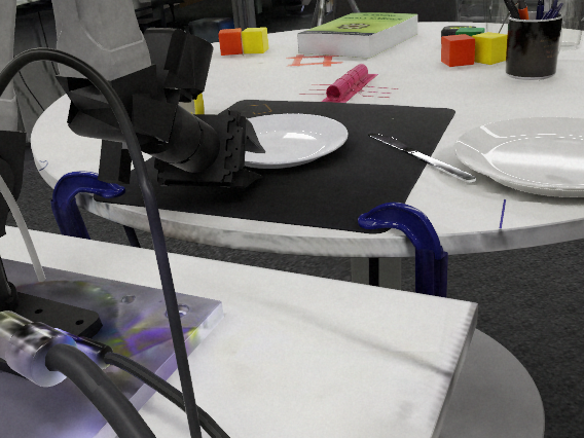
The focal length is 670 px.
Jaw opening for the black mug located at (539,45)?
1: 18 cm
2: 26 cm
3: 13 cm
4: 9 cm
4: 9 cm
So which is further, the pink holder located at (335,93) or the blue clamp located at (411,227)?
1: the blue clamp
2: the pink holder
2: the pink holder
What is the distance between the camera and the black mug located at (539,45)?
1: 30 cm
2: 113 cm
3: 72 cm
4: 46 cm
2: 113 cm
